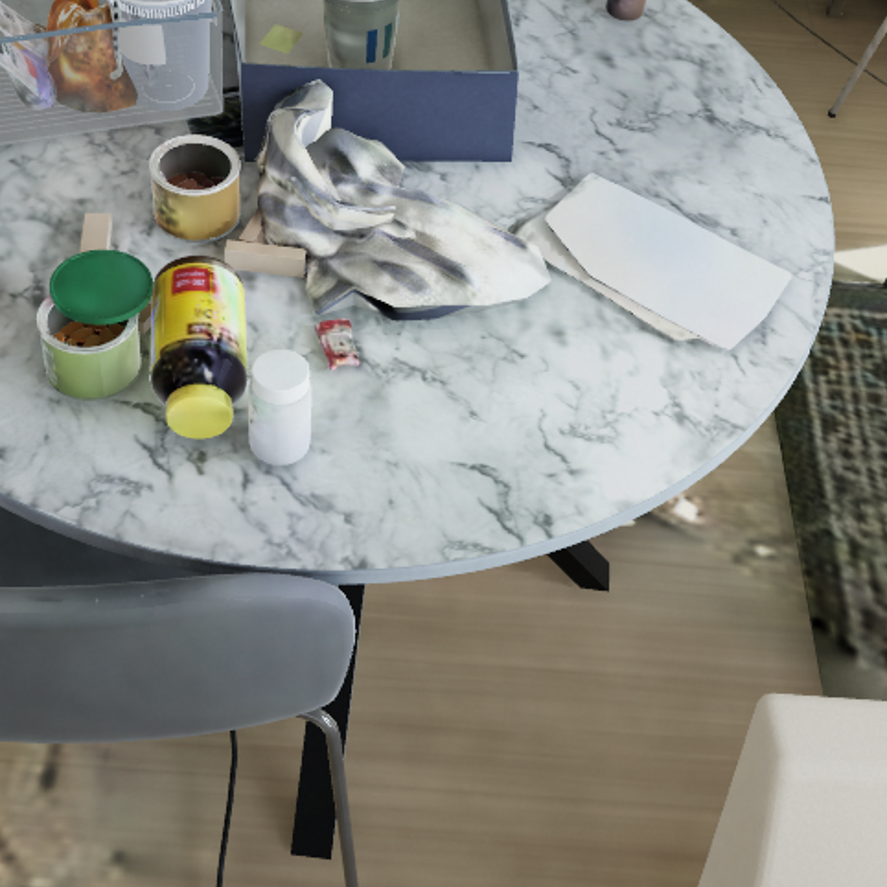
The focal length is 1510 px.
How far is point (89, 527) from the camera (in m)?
1.223
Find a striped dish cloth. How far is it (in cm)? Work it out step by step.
Position in the image: (490, 267)
Edge pixels: (259, 151), (468, 312)
Apparent span = √((468 - 259)² + (312 - 151)²) = 264 px
True span ≈ 26.4 cm
Distance from the camera = focal length × true span / apparent span = 1510 × 26.4 / 264 = 151.0 cm
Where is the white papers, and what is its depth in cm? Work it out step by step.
Position in the image: (674, 265)
Edge pixels: (539, 206), (761, 321)
Apparent span = √((761 - 539)² + (321 - 206)²) = 250 px
True span ≈ 25.6 cm
Distance from the camera = focal length × true span / apparent span = 1510 × 25.6 / 250 = 154.6 cm
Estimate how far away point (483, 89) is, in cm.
148.4
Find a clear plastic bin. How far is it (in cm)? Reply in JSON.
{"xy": [137, 80], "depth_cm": 151.3}
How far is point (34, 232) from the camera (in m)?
1.441
